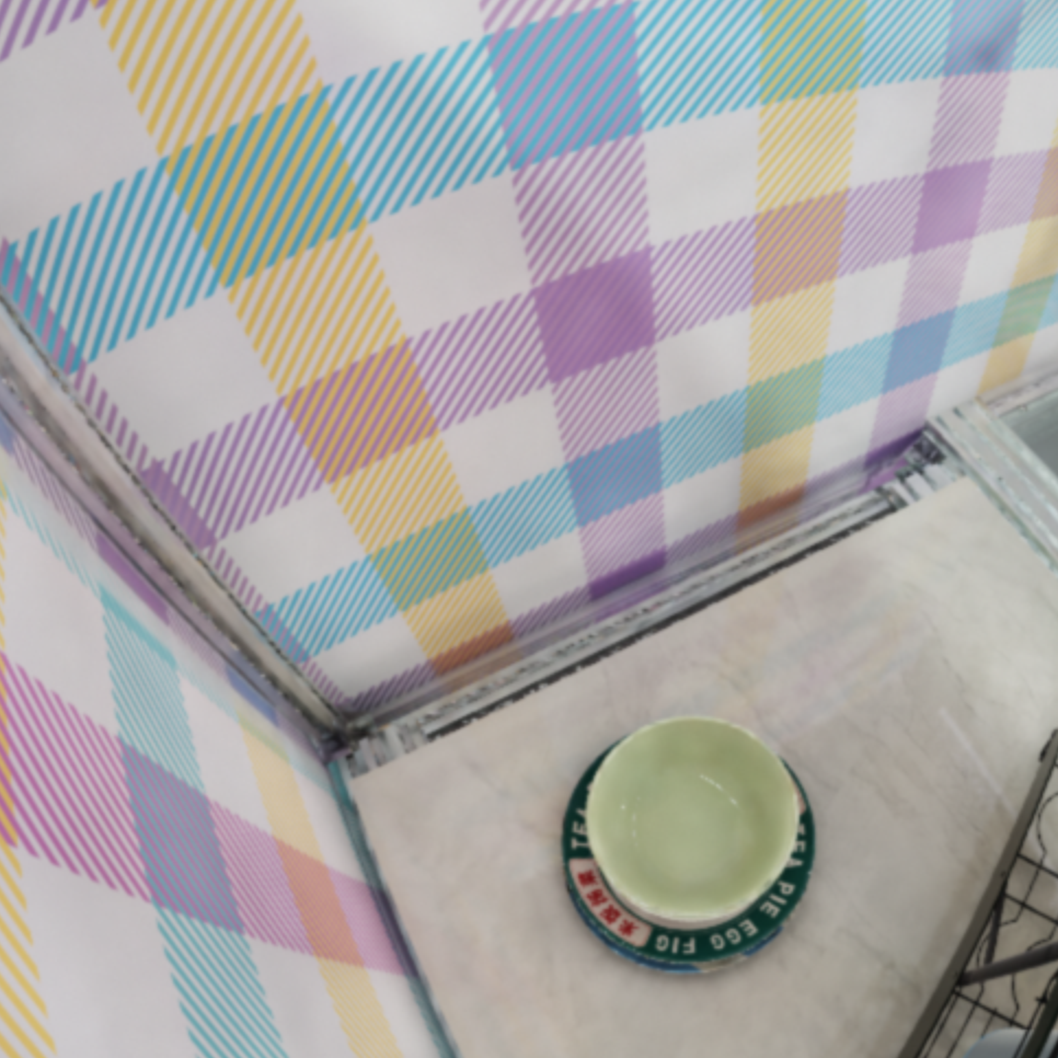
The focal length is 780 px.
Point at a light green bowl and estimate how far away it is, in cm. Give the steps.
Location: (682, 807)
Edges: (584, 818), (798, 818)
Size in pixels = 798 - 584 = 214 px
Real size: about 15.6 cm
Depth = focal length * real size / size in pixels = 780 * 15.6 / 214 = 56.9 cm
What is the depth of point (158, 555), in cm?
45.9
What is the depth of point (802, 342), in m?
0.64
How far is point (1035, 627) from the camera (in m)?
0.68
